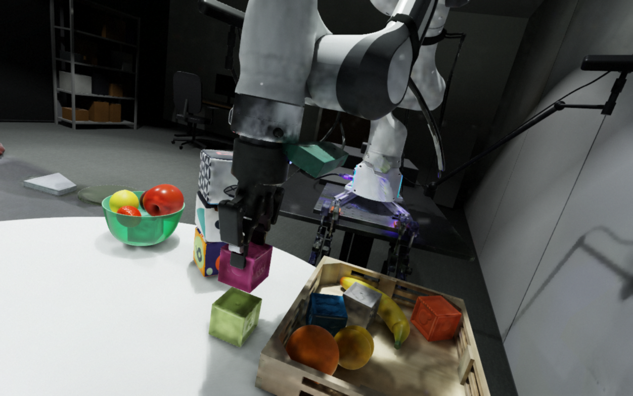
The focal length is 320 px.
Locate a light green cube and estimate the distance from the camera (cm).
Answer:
[243,307], 46.6 cm

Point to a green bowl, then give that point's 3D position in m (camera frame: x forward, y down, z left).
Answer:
(133,235), at (0.616, 0.073, 0.357)

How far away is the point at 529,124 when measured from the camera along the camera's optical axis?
3.646 ft

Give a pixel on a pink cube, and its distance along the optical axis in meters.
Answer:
(261, 258), 0.453 meters

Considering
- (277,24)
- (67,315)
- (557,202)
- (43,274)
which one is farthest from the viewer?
(557,202)

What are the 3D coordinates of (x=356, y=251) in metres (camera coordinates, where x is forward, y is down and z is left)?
(0.953, 0.161, -0.120)

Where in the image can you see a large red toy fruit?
(155, 203)

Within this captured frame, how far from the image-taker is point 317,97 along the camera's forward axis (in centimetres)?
42.3

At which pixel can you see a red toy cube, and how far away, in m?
(444, 321), 0.538 m

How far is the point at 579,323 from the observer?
1151 mm

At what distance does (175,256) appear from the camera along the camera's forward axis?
2.126 feet

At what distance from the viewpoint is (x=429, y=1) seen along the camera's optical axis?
42.2 cm

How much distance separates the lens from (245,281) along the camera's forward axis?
1.446 feet

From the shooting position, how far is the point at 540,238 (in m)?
1.71

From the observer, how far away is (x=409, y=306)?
62.5cm

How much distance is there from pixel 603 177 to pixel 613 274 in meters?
0.45

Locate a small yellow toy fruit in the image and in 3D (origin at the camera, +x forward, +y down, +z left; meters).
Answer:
(352, 342), at (0.427, 0.195, -0.049)

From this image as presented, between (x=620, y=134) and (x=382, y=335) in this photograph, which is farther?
(x=620, y=134)

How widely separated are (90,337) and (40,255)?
0.26 m

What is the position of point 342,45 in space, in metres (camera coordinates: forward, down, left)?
(0.380, -0.183, -0.032)

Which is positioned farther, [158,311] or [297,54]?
[158,311]

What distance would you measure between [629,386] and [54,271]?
139.0 cm

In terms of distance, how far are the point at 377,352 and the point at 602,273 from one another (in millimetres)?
1105
